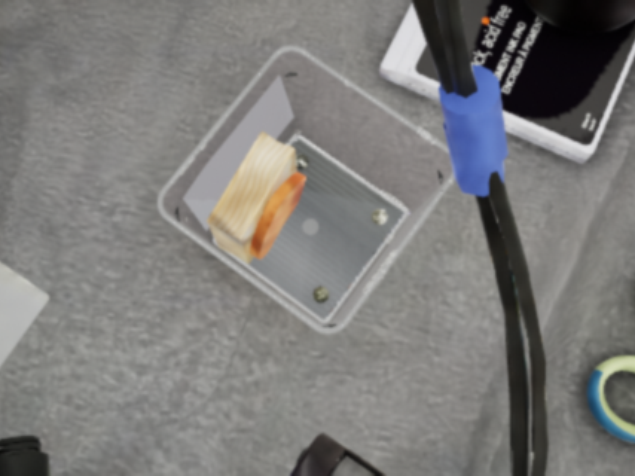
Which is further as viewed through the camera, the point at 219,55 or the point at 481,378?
the point at 219,55

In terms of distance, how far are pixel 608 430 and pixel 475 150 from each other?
31.1 cm

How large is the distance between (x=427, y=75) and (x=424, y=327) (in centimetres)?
13.3

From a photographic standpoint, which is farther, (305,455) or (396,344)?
(396,344)

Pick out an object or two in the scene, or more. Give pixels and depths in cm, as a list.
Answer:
- tan block (250, 237): 41.3 cm

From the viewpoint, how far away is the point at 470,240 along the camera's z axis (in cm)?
45.4

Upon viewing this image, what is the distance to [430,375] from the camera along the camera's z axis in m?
0.44

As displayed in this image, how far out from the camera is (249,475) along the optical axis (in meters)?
0.42

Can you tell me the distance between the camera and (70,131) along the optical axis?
0.47 m

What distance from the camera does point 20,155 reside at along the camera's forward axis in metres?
0.47

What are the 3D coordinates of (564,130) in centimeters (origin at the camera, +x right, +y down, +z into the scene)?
(12.8, -5.6, 45.0)

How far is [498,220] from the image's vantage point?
0.17m

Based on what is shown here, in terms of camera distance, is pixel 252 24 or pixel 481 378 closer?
pixel 481 378

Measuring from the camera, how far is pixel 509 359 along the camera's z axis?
0.673 ft

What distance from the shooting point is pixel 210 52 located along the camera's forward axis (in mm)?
480

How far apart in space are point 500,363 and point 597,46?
177 millimetres

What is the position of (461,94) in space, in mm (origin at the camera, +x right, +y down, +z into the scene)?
(24, -24, 144)

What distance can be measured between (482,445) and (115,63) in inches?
11.09
